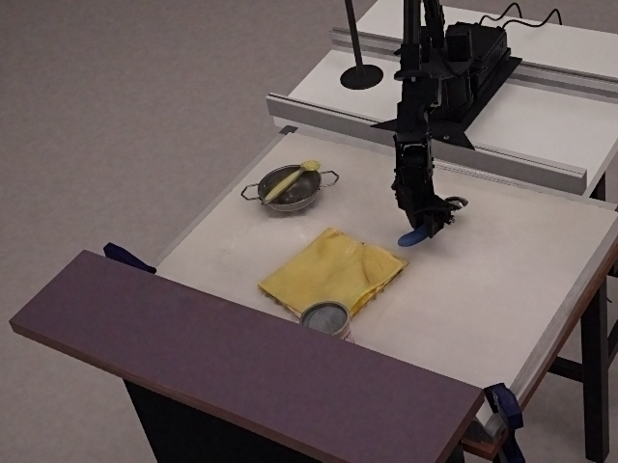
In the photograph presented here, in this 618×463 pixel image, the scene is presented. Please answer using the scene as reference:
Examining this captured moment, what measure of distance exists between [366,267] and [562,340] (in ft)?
0.950

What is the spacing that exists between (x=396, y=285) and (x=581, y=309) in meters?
0.250

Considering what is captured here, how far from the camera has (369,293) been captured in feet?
5.121

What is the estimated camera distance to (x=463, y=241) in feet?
5.316

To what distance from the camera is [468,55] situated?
5.665 ft

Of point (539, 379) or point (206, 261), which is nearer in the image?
point (539, 379)

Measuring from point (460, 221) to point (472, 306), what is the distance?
0.176 meters

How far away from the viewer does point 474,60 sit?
1.795 m

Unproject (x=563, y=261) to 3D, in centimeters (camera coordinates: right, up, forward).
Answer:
(34.5, -4.1, 155.3)

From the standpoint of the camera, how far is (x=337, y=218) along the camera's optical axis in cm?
170.9

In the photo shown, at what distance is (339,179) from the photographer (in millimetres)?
1779

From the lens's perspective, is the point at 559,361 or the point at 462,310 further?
the point at 559,361

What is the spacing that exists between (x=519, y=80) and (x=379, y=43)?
26.3cm

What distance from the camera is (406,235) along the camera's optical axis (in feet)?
5.185

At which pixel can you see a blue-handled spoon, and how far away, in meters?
[412, 237], 1.578 meters

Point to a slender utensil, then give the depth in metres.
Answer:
[305, 165], 1.765 metres

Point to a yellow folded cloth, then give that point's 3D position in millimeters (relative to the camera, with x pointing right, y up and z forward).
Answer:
(334, 256), at (36, -35, 1622)

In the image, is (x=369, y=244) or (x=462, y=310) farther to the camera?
(x=369, y=244)

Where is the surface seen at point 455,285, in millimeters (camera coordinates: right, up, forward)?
(199, -73, 1557)

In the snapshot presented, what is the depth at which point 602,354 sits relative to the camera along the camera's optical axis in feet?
6.586
